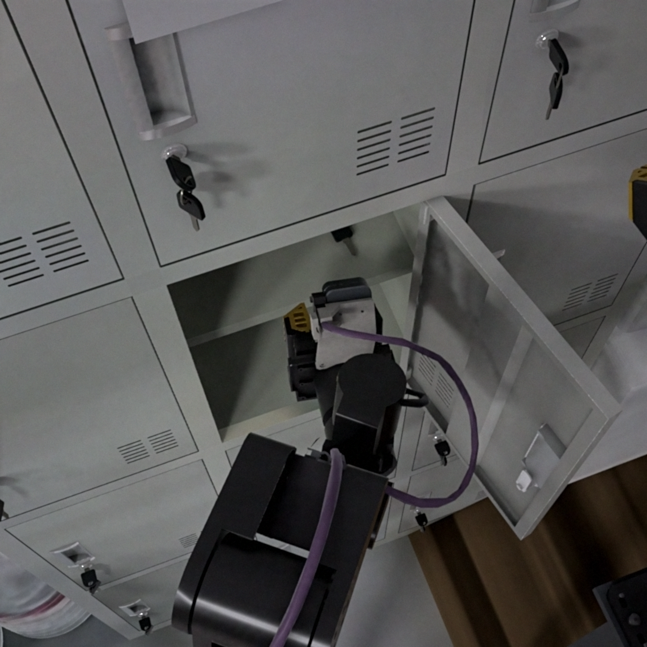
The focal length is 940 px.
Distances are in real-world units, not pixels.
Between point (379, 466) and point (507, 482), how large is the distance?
0.351 m

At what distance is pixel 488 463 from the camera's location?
1145 millimetres

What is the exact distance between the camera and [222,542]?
0.535 metres

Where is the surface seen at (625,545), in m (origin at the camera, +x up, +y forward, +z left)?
(-0.454, 1.918, -0.619)

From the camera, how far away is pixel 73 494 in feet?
3.837

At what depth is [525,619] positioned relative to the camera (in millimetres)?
1954

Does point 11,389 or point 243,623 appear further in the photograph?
point 11,389

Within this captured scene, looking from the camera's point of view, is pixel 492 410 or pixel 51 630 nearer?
pixel 492 410

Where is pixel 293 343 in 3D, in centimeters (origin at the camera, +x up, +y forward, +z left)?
(-2.0, 89.5, 2.9)

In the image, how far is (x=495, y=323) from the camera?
866mm

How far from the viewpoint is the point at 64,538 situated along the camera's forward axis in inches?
51.19

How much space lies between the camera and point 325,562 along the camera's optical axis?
52.6 centimetres

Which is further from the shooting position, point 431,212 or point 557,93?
point 431,212

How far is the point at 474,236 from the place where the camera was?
83.8cm

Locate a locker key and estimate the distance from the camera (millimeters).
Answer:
(183, 178), 655 millimeters

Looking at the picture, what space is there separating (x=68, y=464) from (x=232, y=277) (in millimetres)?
289

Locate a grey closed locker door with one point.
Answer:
(29, 141)

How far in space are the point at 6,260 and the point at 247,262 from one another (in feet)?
1.081

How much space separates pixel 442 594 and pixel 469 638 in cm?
10.6
